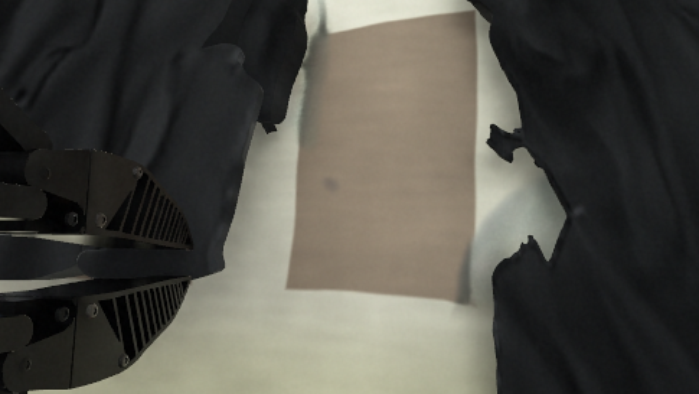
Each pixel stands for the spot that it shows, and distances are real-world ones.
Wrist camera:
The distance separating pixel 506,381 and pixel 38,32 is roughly 26 cm.
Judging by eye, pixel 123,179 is 13 cm from the camera.
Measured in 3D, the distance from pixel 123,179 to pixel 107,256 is 4 cm.
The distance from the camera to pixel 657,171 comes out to 19 cm.
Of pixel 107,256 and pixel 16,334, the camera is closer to pixel 16,334.
